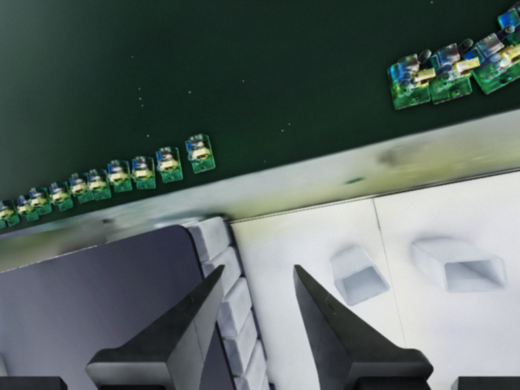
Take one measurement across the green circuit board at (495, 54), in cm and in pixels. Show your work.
Actual size ≈ 4.4 cm
Opposite edges: (486, 37), (510, 82)
Size in pixels = √((510 − 486)² + (82 − 37)²) = 51 px
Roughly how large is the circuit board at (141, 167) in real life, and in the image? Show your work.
Actual size ≈ 4.4 cm
Opposite edges: (141, 156), (143, 188)
Size in pixels = √((143 − 141)² + (188 − 156)²) = 32 px
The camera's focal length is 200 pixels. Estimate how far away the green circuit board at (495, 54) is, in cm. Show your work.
Depth = focal length × actual size / size in pixels = 200 × 4.4 / 51 = 17.3 cm
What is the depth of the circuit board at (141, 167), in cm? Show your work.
Depth = focal length × actual size / size in pixels = 200 × 4.4 / 32 = 27.5 cm
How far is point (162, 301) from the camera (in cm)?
19.9
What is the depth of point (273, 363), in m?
0.236
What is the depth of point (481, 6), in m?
0.179
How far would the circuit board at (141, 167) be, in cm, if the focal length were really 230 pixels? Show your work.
Depth = focal length × actual size / size in pixels = 230 × 4.4 / 32 = 31.6 cm
